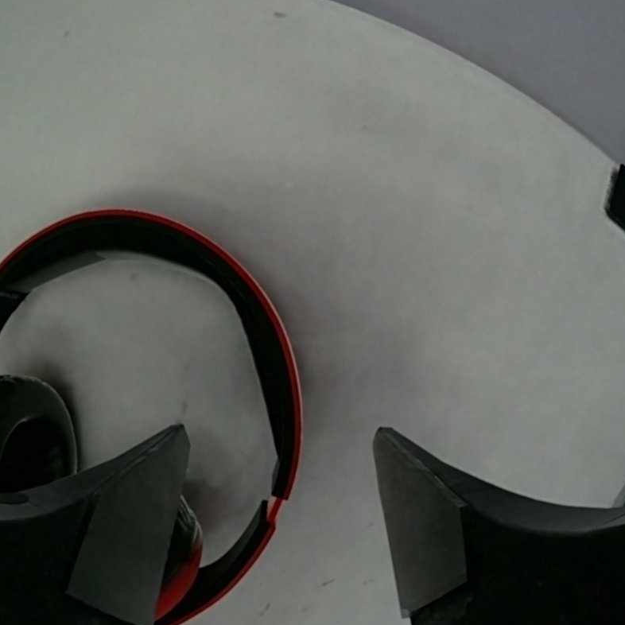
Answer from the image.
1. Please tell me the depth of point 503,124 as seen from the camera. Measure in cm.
About 17.6 cm from the camera.
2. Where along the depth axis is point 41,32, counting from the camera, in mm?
Depth: 168 mm.
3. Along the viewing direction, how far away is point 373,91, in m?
The depth is 0.175 m.
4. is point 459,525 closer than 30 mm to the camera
nope
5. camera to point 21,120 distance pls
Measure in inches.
Its depth is about 6.8 in.
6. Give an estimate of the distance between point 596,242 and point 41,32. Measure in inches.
It comes to 14.4 in.
